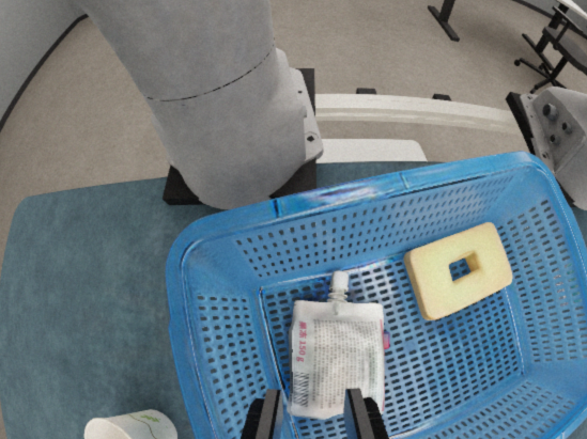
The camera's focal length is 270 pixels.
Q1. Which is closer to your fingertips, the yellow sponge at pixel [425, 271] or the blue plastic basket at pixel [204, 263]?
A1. blue plastic basket

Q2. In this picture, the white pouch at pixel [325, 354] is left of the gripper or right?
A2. right

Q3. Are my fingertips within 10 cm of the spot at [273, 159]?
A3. nope

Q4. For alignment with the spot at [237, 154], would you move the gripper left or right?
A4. left

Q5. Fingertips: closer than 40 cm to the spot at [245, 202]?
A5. yep

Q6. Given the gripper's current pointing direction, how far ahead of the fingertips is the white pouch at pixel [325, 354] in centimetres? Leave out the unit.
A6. 9.4

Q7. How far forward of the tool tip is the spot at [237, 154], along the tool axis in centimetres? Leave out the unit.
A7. 11.5

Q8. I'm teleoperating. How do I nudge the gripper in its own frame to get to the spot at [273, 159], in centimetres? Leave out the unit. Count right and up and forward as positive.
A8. (-3.4, 13.1, 14.5)

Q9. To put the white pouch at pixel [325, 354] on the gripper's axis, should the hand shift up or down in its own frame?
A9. down

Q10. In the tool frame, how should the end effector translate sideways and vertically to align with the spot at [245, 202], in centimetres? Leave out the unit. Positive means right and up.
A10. (-6.5, 9.2)

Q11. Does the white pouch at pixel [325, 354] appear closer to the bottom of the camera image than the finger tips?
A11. nope

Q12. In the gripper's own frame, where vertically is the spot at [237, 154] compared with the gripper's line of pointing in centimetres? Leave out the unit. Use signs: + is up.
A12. 13.3

